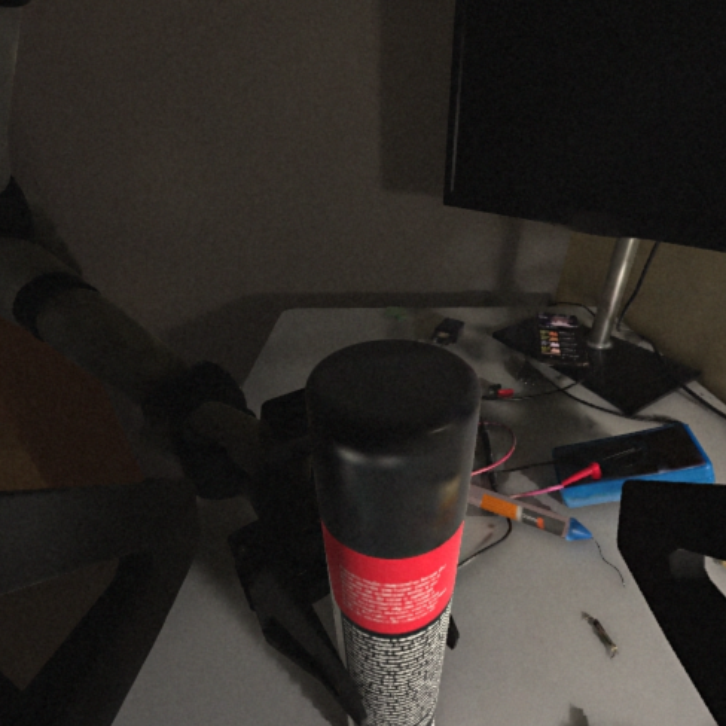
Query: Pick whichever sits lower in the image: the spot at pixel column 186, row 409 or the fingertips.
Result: The fingertips
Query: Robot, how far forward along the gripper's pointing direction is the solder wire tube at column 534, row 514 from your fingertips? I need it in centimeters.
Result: 26.6 centimeters
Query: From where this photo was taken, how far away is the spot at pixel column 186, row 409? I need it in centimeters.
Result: 30.7 centimeters
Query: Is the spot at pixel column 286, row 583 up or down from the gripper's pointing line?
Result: Down
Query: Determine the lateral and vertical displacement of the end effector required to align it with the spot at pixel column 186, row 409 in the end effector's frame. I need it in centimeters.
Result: Left 16.0 centimeters, down 3.6 centimeters
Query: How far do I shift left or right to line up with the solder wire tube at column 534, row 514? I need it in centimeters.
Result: Right 12.4 centimeters
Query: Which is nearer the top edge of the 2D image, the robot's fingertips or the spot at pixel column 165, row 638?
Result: The robot's fingertips
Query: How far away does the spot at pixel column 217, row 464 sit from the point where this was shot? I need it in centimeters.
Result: 27.7 centimeters
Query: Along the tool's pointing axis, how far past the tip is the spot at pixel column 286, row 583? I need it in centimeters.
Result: 10.4 centimeters
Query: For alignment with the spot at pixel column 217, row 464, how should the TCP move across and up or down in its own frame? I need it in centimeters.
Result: Left 12.3 centimeters, down 6.5 centimeters
